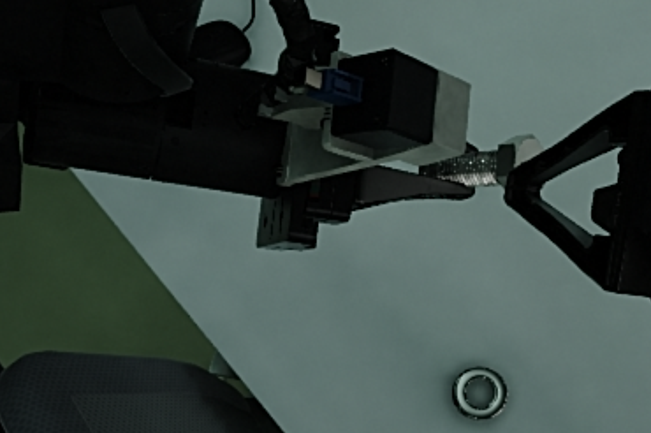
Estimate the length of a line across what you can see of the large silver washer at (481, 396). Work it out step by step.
Real span ≈ 3.5 cm
Opposite edges: (481, 368), (481, 420)
Span in the image = 420 − 368 = 52 px
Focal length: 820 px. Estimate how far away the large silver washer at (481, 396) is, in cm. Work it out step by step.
Depth = focal length × real span / span in the image = 820 × 3.5 / 52 = 55.2 cm
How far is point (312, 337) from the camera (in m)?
0.584
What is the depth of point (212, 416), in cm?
58.1
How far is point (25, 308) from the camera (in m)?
1.379
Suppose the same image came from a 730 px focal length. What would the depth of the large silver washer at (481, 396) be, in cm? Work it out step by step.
Depth = focal length × real span / span in the image = 730 × 3.5 / 52 = 49.1 cm
